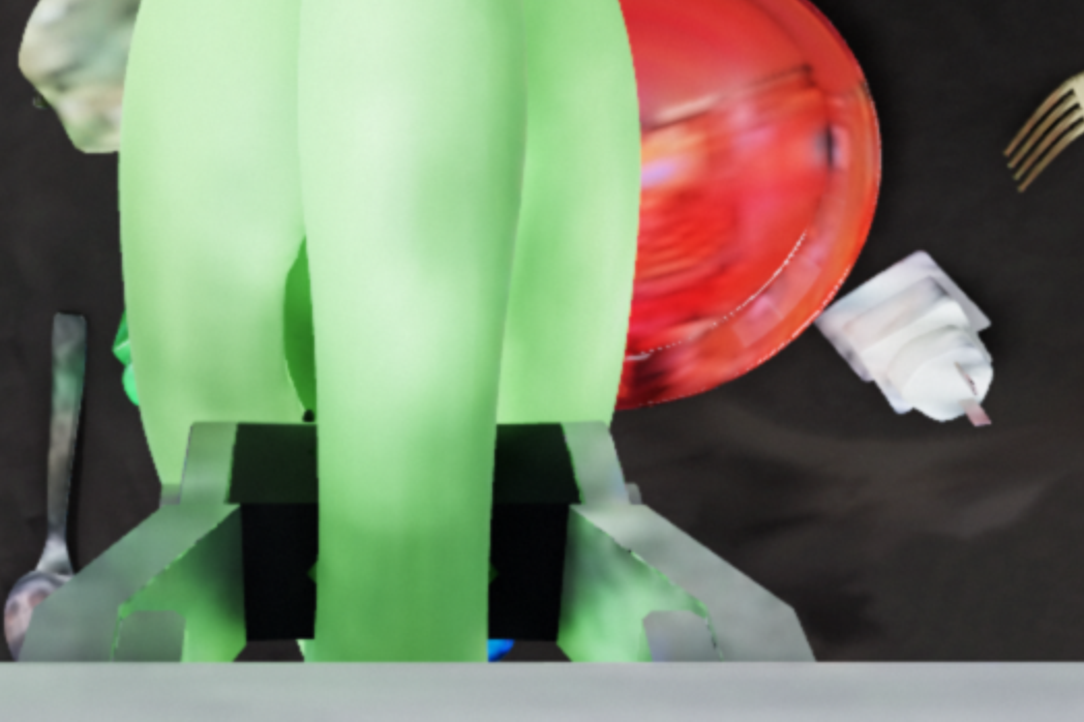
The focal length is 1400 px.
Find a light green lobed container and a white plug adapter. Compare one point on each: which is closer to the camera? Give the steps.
Light green lobed container: pixel (371, 13), depth ≈ 11.7 cm
White plug adapter: pixel (878, 334), depth ≈ 57.3 cm
Comparison: 11.7 < 57.3
Answer: light green lobed container
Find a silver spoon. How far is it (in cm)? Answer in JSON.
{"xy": [67, 356], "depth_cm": 60.1}
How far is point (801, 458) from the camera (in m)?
0.62
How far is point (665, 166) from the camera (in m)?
0.56
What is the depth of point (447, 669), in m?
0.11
